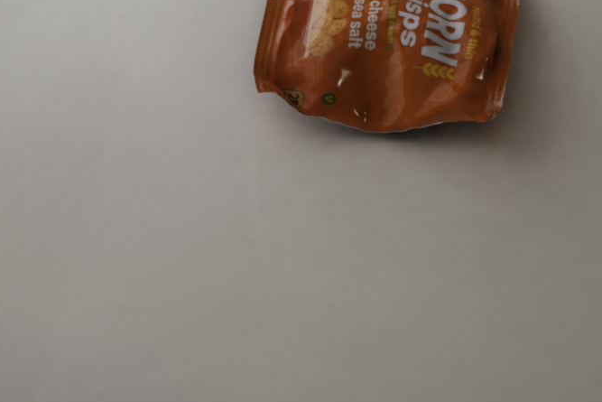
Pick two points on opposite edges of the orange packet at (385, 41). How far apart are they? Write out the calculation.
Physical size ≈ 14.7 cm
Edge pixels: (261, 26), (510, 56)
Size in the image = √((510 - 261)² + (56 - 26)²) = 251 px
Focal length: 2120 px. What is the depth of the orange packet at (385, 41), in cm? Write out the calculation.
Distance from the camera = focal length · physical size / size in the image = 2120 · 14.7 / 251 = 124.2 cm
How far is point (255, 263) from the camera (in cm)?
116.5
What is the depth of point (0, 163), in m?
1.224
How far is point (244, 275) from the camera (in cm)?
116.0
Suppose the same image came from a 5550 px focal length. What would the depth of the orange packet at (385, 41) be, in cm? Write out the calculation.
Distance from the camera = focal length · physical size / size in the image = 5550 · 14.7 / 251 = 325.0 cm
